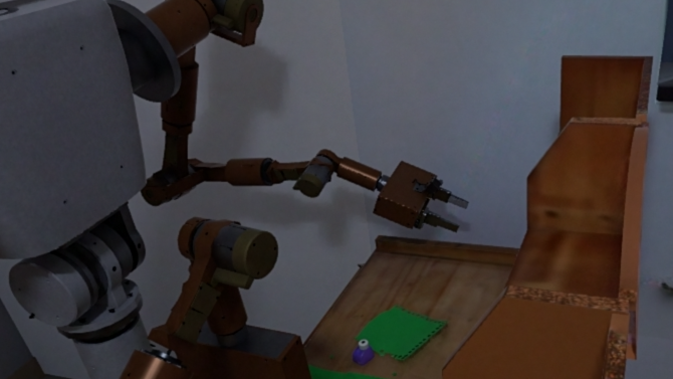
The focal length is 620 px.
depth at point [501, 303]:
43.1cm
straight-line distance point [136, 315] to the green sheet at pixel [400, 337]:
41.8cm
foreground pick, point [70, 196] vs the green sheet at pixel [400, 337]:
Point [70, 196]
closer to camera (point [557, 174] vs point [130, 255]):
Point [557, 174]
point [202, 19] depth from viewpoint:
108.3cm
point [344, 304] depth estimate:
115.0cm
